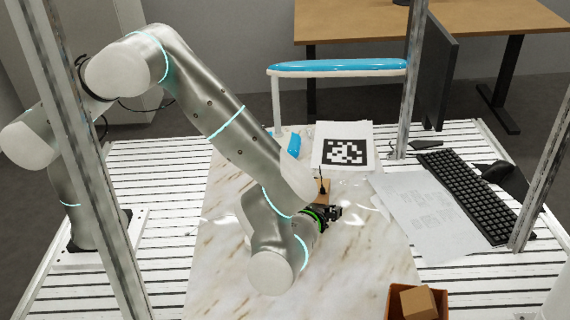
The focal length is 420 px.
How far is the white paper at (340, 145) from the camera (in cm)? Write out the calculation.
Physical size ≈ 21.9 cm
Opposite edges: (313, 145), (373, 145)
Size in pixels = 373 − 313 = 60 px
Distance from the camera = focal length × physical size ÷ size in pixels = 420 × 21.9 ÷ 60 = 153.3 cm
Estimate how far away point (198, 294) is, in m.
1.101
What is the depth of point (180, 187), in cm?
145.5
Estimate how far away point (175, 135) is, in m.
3.044
